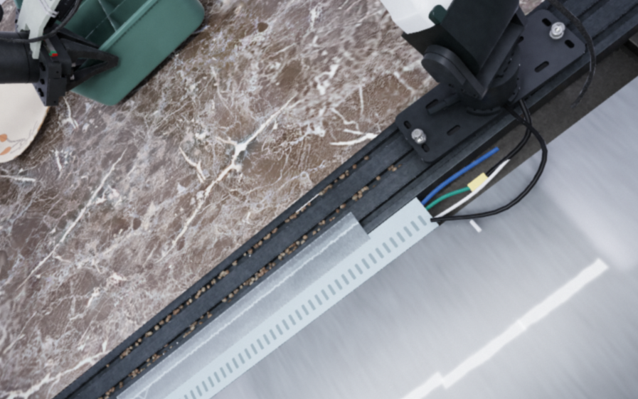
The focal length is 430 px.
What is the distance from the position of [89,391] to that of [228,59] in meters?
0.50

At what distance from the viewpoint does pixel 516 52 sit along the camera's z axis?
0.40m

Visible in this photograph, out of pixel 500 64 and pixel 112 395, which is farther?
pixel 112 395

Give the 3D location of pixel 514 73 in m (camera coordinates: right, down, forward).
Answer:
(0.183, -0.118, 0.394)

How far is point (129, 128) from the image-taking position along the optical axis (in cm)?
65.8

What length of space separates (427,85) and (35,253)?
0.63 m

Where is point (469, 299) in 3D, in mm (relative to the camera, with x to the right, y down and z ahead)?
(156, 104, 438)

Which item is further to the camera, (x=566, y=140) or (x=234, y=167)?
(x=234, y=167)

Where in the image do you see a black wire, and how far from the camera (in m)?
[498, 210], 0.417 m

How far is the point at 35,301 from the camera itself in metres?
0.66

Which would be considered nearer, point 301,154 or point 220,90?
point 301,154

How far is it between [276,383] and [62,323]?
0.35 metres

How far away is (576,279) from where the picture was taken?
1.331ft

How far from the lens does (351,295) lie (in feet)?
1.60

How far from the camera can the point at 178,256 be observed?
0.58 meters

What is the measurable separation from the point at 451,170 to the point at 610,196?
15.6 cm

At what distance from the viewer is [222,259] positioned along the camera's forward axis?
0.55m

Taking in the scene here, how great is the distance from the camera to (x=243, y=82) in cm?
59.8
